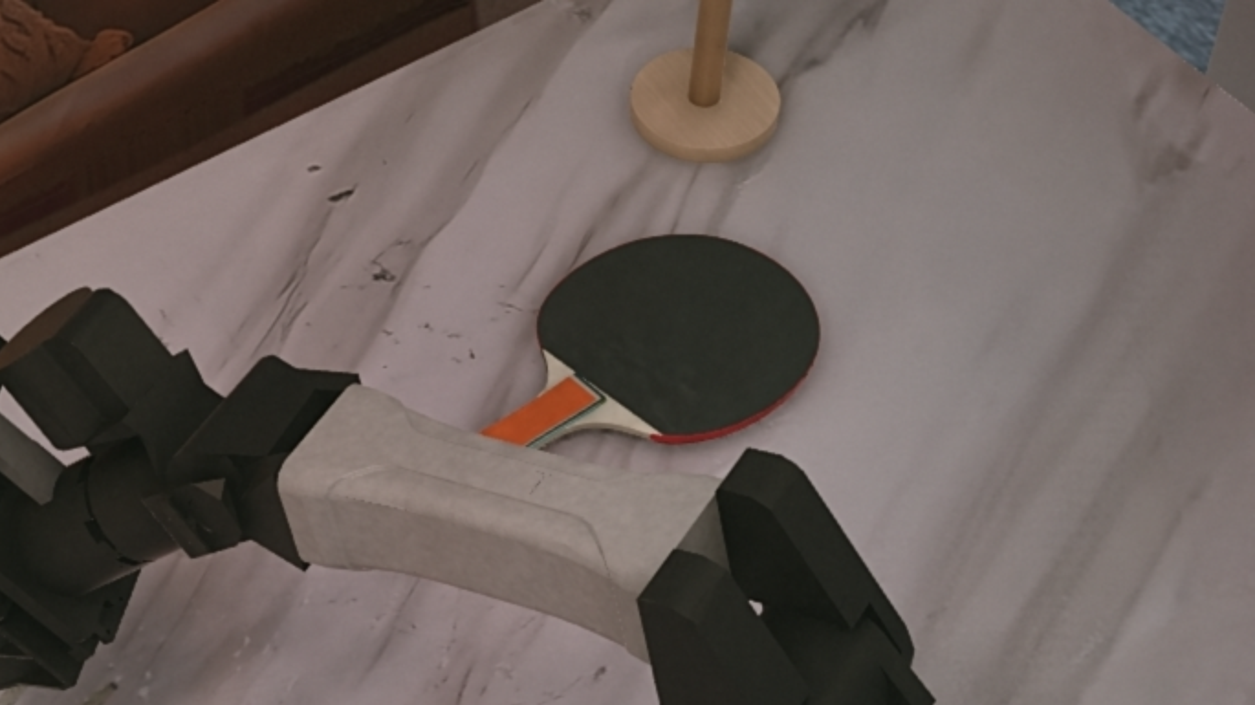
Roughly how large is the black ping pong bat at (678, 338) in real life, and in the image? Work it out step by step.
True span ≈ 16.0 cm
Opposite edges: (538, 344), (820, 333)
Span in the image = √((820 − 538)² + (344 − 333)²) = 282 px
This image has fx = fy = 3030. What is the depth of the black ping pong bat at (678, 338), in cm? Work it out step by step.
Depth = focal length × true span ÷ span in the image = 3030 × 16.0 ÷ 282 = 171.9 cm
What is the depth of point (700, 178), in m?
1.805
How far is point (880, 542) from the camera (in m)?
1.626
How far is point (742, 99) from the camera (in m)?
1.829
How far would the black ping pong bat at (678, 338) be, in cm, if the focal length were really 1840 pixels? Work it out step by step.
Depth = focal length × true span ÷ span in the image = 1840 × 16.0 ÷ 282 = 104.4 cm
